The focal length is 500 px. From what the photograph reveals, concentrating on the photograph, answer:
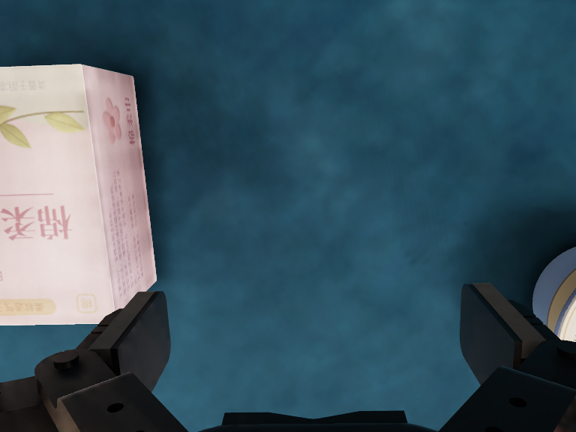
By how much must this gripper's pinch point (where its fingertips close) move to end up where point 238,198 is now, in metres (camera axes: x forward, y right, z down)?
(0.078, -0.030, -0.037)

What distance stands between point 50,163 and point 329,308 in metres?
0.136

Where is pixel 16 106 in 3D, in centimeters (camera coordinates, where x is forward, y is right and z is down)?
(17.5, -9.5, -3.8)

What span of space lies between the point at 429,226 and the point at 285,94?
8.8cm

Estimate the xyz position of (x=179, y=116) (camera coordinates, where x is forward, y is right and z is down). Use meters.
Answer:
(0.224, -0.048, -0.044)

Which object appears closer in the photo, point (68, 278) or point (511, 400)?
point (511, 400)

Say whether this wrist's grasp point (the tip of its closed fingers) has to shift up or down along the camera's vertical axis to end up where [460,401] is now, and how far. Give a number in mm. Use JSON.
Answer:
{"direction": "down", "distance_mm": 63}

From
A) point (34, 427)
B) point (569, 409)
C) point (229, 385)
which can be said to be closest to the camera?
point (569, 409)

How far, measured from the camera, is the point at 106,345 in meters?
0.111

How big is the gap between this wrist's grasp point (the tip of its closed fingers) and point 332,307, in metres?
0.089

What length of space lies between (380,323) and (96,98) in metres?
0.159

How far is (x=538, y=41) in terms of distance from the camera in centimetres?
21.2

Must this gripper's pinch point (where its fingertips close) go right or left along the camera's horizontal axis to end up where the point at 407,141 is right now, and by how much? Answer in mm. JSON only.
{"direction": "right", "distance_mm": 46}

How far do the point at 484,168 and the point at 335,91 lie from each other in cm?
7.5

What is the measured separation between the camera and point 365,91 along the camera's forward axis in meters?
0.218

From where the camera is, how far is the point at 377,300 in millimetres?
237

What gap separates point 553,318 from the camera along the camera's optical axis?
0.201 metres

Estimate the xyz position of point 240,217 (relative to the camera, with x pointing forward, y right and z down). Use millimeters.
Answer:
(232, -22, 1)

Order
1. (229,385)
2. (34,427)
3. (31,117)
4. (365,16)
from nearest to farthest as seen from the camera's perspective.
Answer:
(34,427)
(31,117)
(365,16)
(229,385)

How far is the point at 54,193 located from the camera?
181 millimetres

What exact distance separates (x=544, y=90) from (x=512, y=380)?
0.173m

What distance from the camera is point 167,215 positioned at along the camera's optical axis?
23.3 cm

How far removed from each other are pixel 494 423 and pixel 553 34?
0.637ft

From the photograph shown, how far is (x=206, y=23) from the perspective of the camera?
0.215m

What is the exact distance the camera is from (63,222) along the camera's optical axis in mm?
183

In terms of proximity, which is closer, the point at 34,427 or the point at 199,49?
the point at 34,427

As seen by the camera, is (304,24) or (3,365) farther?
(3,365)
